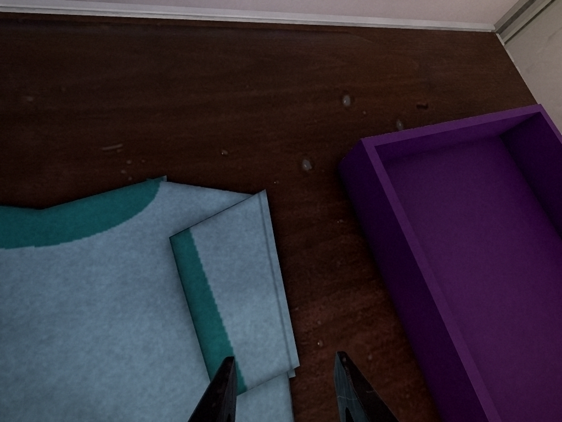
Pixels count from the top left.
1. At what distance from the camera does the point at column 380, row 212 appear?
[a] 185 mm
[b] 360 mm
[a]
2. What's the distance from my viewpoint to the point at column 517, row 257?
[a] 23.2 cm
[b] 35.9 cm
[a]
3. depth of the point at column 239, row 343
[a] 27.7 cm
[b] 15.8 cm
[b]
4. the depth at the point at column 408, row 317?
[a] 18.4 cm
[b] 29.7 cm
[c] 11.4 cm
[a]
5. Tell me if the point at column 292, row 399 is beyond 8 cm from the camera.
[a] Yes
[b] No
[a]
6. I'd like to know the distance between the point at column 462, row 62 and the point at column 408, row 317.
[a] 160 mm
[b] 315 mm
[b]
